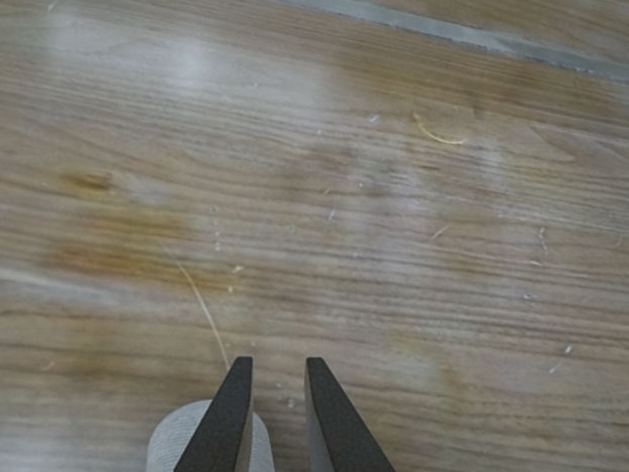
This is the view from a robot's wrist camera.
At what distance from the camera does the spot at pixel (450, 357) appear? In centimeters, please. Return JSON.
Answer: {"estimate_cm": 23.7}
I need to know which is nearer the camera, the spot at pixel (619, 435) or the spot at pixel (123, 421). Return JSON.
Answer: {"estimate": "spot at pixel (123, 421)"}
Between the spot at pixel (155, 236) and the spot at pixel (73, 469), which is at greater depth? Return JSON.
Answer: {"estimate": "spot at pixel (155, 236)"}
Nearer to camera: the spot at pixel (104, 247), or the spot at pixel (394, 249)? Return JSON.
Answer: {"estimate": "spot at pixel (104, 247)"}
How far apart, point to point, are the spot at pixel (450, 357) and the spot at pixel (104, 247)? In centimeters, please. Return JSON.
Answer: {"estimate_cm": 19.5}
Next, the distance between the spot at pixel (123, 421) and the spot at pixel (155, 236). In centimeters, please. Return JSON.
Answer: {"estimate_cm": 9.2}
